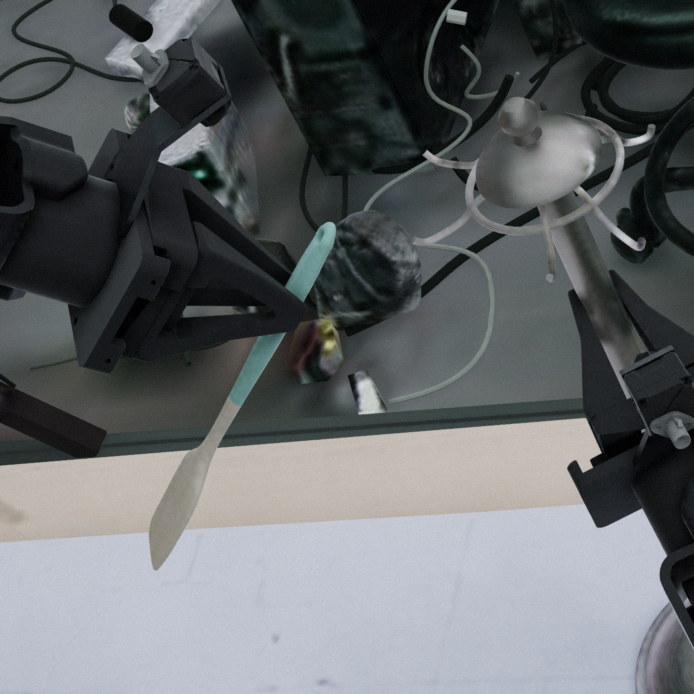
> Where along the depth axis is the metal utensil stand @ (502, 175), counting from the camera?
around 0.985 m
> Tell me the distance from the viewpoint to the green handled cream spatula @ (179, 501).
around 1.074 m
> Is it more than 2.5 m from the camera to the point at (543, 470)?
no
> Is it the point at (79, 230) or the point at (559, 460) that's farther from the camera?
the point at (559, 460)
